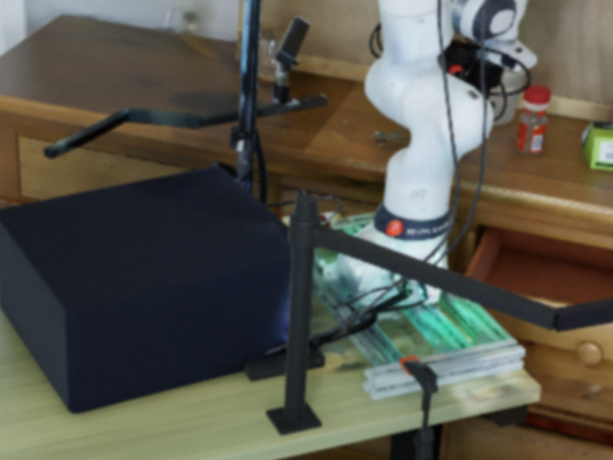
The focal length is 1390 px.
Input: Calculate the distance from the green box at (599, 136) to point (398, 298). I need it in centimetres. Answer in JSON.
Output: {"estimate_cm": 65}
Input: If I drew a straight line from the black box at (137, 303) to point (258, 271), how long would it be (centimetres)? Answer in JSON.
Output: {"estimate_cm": 21}
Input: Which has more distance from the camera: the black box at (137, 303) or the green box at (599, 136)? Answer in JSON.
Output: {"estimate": "green box"}
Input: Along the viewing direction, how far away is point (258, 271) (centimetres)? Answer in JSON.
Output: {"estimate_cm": 219}
